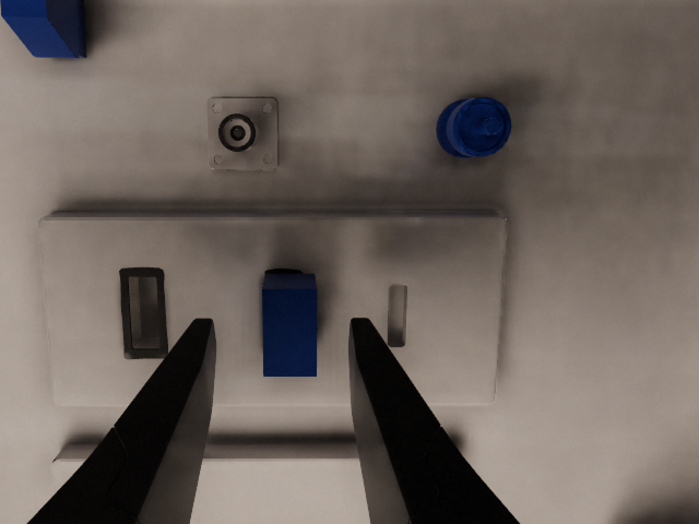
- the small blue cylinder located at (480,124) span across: 1.8 cm.
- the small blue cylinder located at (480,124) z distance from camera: 13.0 cm.
